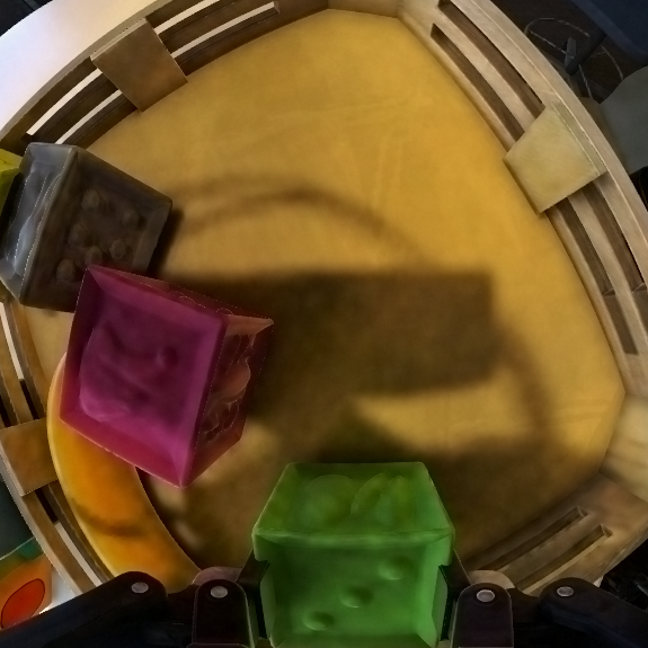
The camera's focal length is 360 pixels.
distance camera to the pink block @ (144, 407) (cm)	9.6
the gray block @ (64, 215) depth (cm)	9.3
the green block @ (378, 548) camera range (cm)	8.3
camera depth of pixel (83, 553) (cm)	12.3
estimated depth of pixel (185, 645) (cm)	5.6
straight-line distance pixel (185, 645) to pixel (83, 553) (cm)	11.4
